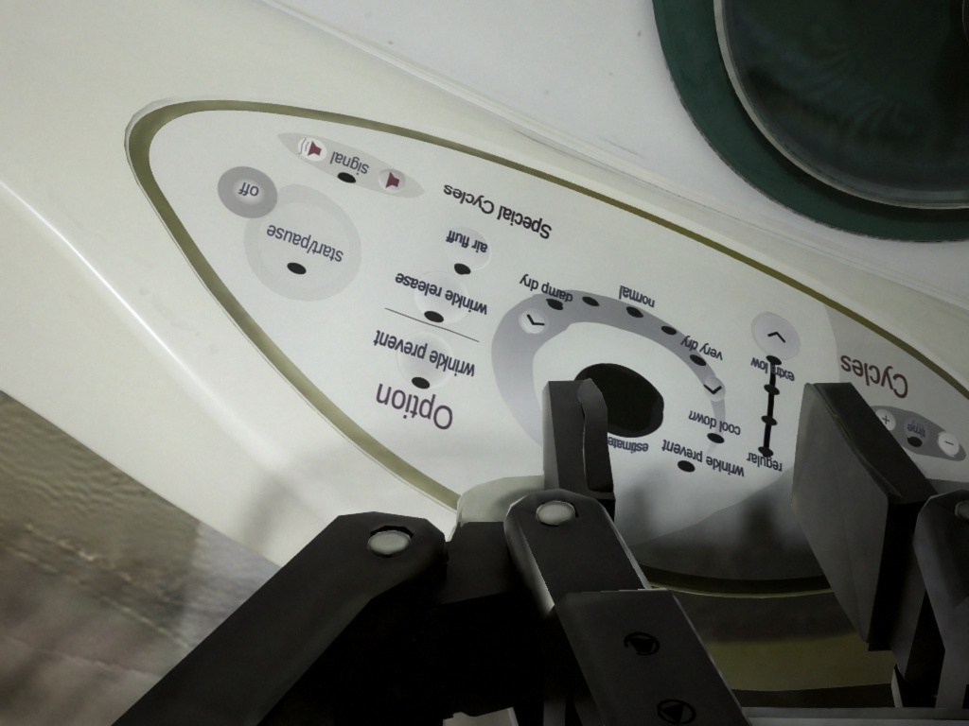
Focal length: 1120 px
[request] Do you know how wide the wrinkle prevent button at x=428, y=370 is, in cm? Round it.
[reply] 2 cm or so.
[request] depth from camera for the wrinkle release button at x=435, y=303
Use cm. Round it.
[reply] It's roughly 37 cm from the lens.
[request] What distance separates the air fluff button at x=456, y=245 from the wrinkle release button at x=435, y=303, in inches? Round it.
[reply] I get 1 in.
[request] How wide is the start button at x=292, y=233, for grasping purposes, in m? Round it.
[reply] Around 0.03 m across.
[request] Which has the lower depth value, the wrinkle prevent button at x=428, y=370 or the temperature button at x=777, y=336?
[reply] The wrinkle prevent button, it seems.
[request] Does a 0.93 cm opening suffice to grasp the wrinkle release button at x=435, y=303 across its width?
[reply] no
